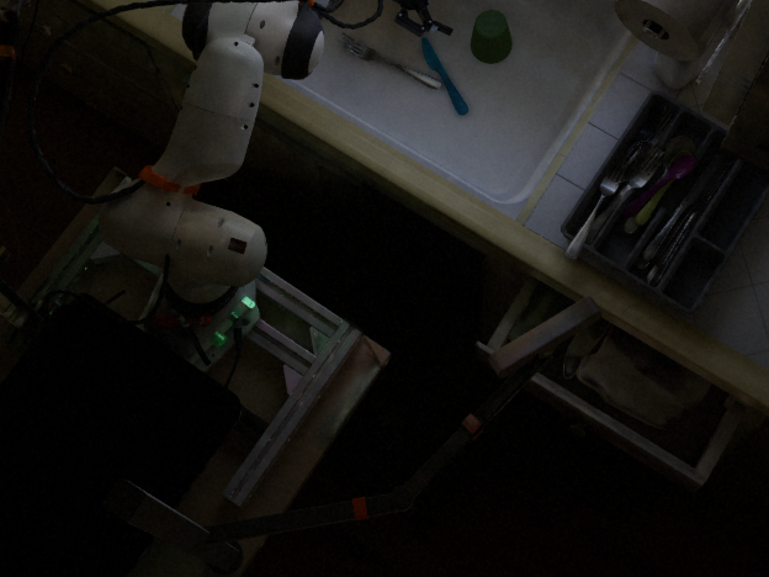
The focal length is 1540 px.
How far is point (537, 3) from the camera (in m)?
2.910
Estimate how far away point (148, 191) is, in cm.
224.4
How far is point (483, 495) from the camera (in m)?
3.322
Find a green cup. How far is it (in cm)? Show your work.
Location: (484, 38)
Opposite edges: (472, 36), (511, 36)
Span in the image = 511 - 472 = 39 px
True span ≈ 7.3 cm
Distance from the camera = focal length · true span / span in the image = 1540 · 7.3 / 39 = 288.3 cm
